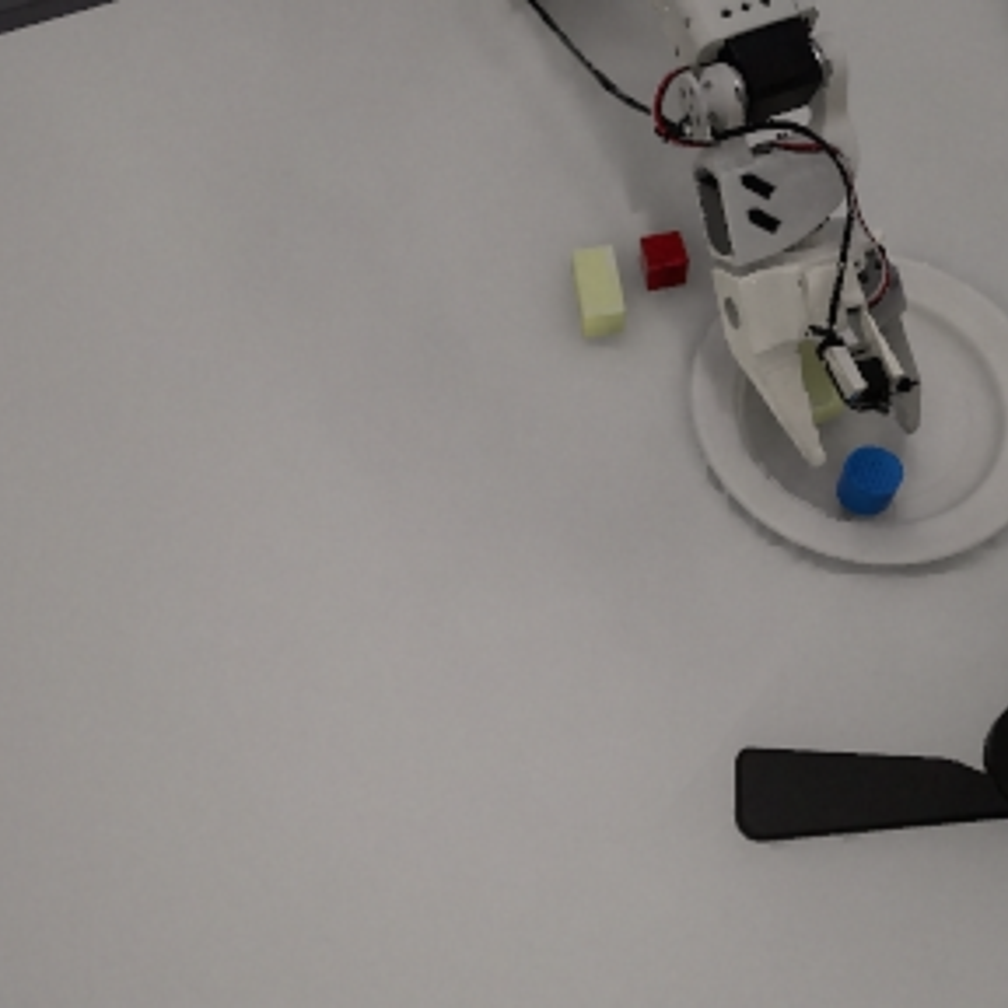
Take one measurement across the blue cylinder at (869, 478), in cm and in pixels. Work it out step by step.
True size: about 3.1 cm
Edge pixels: (854, 510), (885, 448)
Apparent size = sqrt((885 - 854)^2 + (510 - 448)^2) = 69 px
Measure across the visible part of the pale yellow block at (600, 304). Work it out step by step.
True size: about 4.5 cm
Edge pixels: (591, 248), (606, 335)
Apparent size = sqrt((606 - 591)^2 + (335 - 248)^2) = 88 px
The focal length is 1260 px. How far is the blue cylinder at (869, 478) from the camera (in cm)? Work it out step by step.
Distance from the camera = focal length * true size / apparent size = 1260 * 3.1 / 69 = 56.6 cm
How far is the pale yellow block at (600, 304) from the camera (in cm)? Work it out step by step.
Distance from the camera = focal length * true size / apparent size = 1260 * 4.5 / 88 = 64.4 cm
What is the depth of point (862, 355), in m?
0.500
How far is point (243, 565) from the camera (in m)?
0.566
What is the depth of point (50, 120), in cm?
68.1
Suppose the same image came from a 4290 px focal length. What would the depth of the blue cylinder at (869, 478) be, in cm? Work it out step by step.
Distance from the camera = focal length * true size / apparent size = 4290 * 3.1 / 69 = 192.7 cm
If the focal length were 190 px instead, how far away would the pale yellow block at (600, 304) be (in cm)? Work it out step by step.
Distance from the camera = focal length * true size / apparent size = 190 * 4.5 / 88 = 9.7 cm
